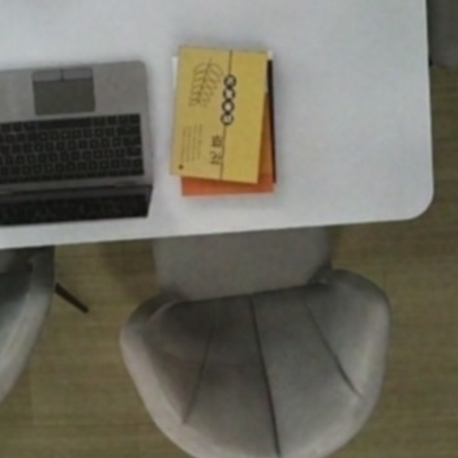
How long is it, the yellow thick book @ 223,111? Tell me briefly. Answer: About 20 cm.
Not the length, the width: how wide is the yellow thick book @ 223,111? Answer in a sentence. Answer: It measures about 14 cm.
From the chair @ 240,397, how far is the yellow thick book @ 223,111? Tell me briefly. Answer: Around 48 cm.
